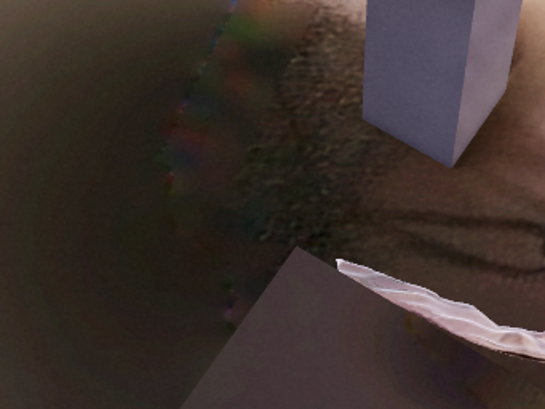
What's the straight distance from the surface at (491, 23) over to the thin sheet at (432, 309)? The straight-line distance between the surface at (491, 23) and the thin sheet at (432, 309) is 1.1 feet.
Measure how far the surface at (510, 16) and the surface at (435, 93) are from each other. A string stretched from the surface at (510, 16) to the surface at (435, 93) would measure 0.4 feet.
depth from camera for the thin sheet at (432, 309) Measured from the camera, the thin sheet at (432, 309) is 5.5 feet away.
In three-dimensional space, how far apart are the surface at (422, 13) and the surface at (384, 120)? Going straight from the surface at (422, 13) to the surface at (384, 120) covers 0.9 feet.
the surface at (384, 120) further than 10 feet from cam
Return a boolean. False
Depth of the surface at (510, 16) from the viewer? The depth of the surface at (510, 16) is 6.2 feet.
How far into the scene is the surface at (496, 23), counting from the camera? In camera coordinates, the surface at (496, 23) has a depth of 6.0 feet.
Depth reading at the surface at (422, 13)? The surface at (422, 13) lies at roughly 5.9 feet from the camera.
